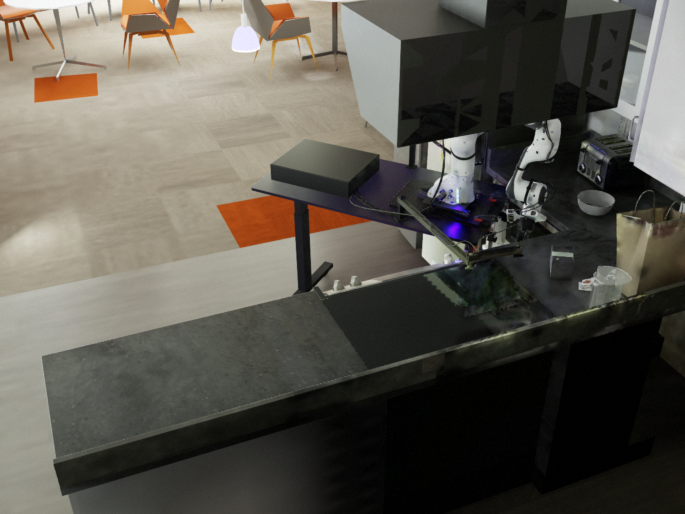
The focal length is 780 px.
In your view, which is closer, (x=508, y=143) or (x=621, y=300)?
(x=621, y=300)

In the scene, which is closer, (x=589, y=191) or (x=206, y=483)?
(x=206, y=483)

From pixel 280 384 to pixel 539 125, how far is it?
1.601 metres

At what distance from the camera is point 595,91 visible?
98.28 inches

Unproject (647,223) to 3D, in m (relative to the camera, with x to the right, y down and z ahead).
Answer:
(1.166, -0.128, 2.983)

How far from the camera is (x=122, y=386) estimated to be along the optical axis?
2.678 meters

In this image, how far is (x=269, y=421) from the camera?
8.218ft

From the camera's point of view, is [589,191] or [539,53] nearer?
[539,53]

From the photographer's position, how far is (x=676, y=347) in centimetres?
402.2

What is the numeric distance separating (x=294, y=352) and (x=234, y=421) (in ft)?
1.481

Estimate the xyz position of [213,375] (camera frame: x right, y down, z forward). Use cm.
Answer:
(-44.9, 41.4, 272.5)

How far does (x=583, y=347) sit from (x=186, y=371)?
148.0cm

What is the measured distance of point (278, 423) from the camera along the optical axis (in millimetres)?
2526

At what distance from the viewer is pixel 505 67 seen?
2.539m

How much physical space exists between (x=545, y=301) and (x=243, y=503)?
138.5cm

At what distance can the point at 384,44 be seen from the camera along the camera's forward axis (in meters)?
2.106

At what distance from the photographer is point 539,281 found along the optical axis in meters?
3.210
